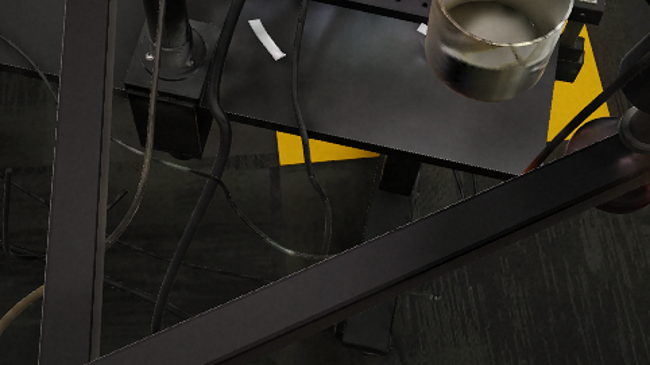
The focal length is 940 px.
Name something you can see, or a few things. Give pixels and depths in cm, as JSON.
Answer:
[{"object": "curled paper strip", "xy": [275, 50], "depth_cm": 86.0}, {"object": "thick cable", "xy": [154, 84], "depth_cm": 67.1}]

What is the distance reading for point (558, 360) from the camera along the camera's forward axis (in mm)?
1519

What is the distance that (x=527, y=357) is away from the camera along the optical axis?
1518 millimetres

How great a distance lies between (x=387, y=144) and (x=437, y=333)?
0.76 m

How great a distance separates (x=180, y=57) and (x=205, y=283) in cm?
78.2

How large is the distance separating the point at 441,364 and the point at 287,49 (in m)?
0.80

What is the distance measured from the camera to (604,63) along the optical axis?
5.737 ft

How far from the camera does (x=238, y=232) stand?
158.1 centimetres

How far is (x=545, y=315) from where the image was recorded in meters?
1.55

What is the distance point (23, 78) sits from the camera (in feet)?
5.50

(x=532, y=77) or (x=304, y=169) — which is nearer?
(x=532, y=77)

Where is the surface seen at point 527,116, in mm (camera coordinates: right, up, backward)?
(183, 60, -847)

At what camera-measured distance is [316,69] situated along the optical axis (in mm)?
856

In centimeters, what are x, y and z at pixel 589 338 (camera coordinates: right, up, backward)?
(43.4, -25.6, -153.6)

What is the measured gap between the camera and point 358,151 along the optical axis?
1648mm

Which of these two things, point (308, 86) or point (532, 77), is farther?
point (308, 86)

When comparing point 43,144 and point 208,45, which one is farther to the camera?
point 43,144

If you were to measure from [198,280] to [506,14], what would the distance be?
95.3 centimetres
